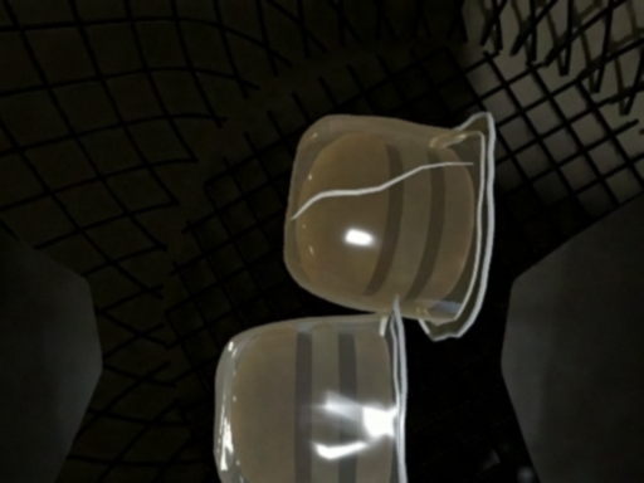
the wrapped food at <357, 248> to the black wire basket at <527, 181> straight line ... 0.046 m
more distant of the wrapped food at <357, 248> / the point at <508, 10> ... the point at <508, 10>
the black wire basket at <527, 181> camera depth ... 0.139 m
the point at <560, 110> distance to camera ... 0.141 m
